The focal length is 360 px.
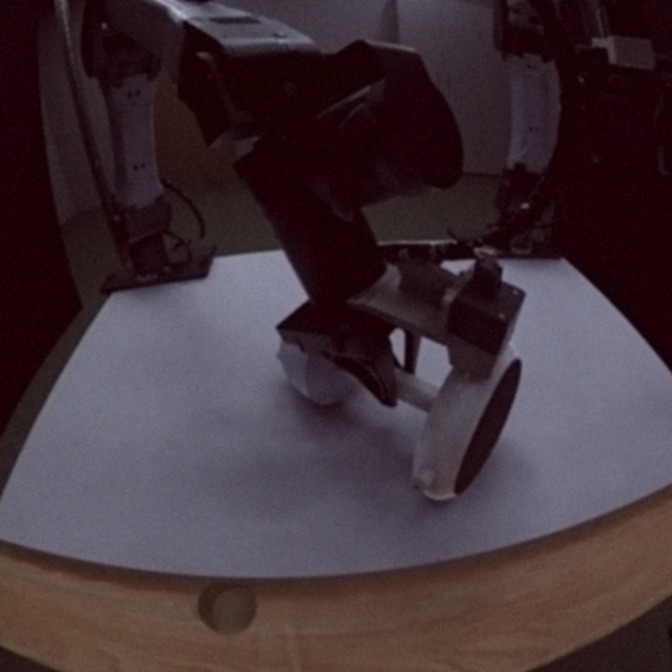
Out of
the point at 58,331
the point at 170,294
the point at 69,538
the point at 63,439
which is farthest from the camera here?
the point at 58,331

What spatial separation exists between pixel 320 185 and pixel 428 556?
24.2 centimetres

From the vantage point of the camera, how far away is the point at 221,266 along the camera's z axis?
563mm

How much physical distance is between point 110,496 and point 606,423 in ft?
1.570

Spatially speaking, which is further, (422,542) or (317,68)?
(422,542)

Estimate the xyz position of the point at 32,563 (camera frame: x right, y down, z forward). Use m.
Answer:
(-0.270, 0.206, 0.197)

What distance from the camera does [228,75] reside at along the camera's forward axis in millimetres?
149

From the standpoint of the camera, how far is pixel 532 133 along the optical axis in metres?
0.436

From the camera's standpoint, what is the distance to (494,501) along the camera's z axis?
0.247 m

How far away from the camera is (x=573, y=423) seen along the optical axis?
30.0 cm

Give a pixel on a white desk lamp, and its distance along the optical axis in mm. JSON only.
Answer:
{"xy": [446, 454], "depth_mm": 190}

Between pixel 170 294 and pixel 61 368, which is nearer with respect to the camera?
pixel 170 294

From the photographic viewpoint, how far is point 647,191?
0.910 metres

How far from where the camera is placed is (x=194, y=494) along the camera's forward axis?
0.255 m

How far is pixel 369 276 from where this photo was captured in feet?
0.700

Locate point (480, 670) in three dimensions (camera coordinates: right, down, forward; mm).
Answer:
(110, 224, 160)

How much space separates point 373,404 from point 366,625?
0.192m

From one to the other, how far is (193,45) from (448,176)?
0.529ft
